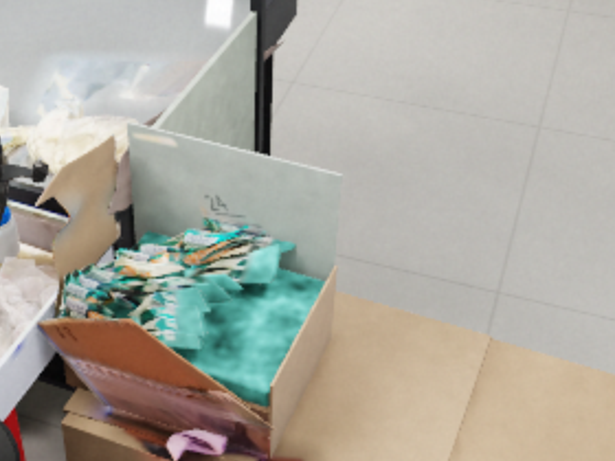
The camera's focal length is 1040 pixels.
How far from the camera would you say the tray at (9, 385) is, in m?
1.58 meters.

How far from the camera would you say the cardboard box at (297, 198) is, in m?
1.69 meters.

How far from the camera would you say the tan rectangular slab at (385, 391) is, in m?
1.78 meters.

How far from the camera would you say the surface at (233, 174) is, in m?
1.71 meters.

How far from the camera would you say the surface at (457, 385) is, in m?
1.80 meters.

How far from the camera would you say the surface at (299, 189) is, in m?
1.68 meters.

